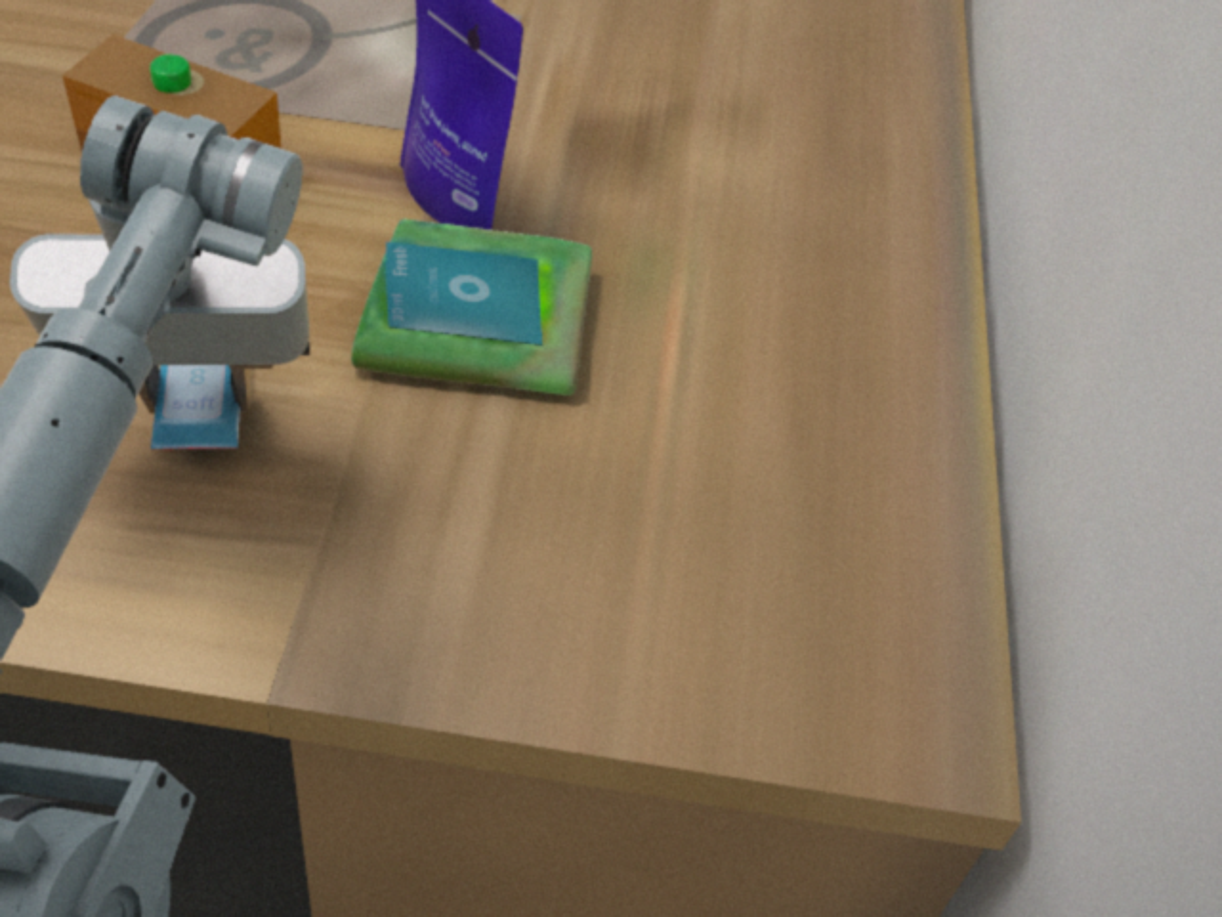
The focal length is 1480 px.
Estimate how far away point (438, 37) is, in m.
1.10
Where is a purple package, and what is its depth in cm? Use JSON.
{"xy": [472, 104], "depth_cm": 109.6}
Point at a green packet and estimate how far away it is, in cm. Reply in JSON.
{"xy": [396, 358], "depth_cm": 103.6}
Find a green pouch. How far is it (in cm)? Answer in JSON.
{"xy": [485, 306], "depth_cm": 106.3}
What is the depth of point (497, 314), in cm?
105.9
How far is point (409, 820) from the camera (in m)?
0.98
